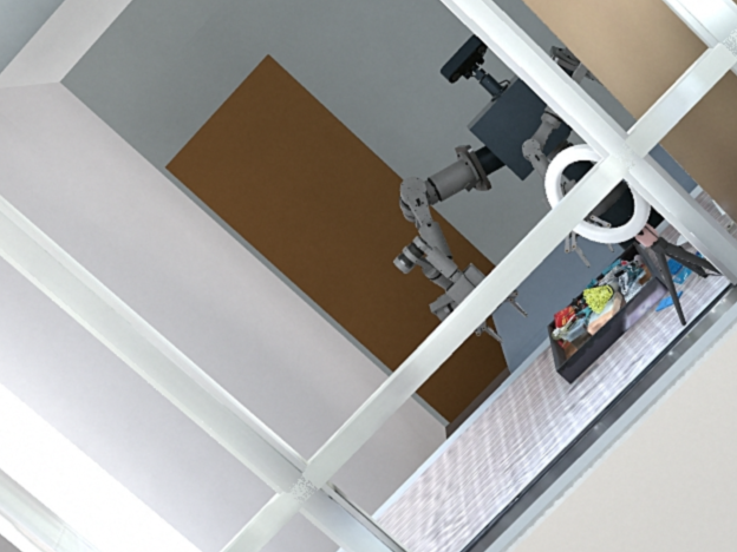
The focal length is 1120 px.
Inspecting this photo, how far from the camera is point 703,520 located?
7.480 feet

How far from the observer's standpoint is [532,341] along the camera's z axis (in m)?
4.22

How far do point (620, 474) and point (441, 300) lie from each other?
0.90 metres

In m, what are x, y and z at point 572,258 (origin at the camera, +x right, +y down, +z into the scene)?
(0.844, -0.071, 4.602)

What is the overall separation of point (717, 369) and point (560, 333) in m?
0.62

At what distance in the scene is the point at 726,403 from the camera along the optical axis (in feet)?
7.31

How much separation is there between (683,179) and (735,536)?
6.891 ft

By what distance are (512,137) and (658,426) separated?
3.889 ft

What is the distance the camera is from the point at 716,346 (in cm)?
222.3

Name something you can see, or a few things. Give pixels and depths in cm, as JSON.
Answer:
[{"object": "tripod", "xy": [605, 234], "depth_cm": 235.6}]

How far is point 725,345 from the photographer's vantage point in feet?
7.23

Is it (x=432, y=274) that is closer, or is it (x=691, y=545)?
(x=691, y=545)

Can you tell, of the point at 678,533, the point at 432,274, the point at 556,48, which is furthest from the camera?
the point at 556,48

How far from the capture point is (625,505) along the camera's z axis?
2.28 metres

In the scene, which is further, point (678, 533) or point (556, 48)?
point (556, 48)

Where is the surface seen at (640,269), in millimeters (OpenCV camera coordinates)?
(669, -16, 2720)

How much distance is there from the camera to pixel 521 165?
10.487 ft

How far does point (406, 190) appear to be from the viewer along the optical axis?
10.375ft
